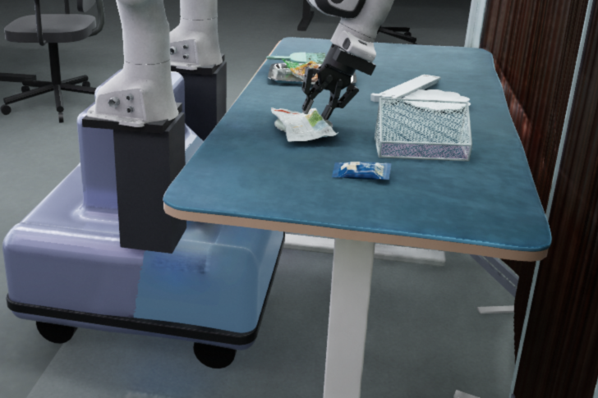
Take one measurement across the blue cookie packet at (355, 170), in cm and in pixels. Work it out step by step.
True size ~ 11.1 cm
Opposite edges: (333, 169), (390, 172)
Size in pixels = sqrt((390 - 333)**2 + (172 - 169)**2) = 57 px
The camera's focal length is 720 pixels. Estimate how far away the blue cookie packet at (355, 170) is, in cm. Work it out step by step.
Depth = focal length * true size / size in pixels = 720 * 11.1 / 57 = 140.2 cm
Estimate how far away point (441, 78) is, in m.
2.07
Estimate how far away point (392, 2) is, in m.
1.57
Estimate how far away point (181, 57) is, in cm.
216.4
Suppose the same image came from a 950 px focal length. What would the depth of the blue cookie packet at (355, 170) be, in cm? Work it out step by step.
Depth = focal length * true size / size in pixels = 950 * 11.1 / 57 = 185.0 cm
